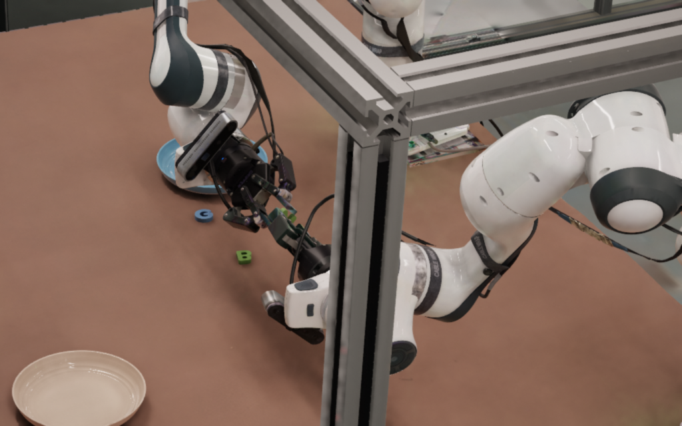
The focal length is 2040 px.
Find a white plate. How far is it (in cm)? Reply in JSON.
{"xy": [66, 374], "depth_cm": 311.0}
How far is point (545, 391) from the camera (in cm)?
313.1
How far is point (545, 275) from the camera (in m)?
3.405
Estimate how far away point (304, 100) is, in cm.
389.3
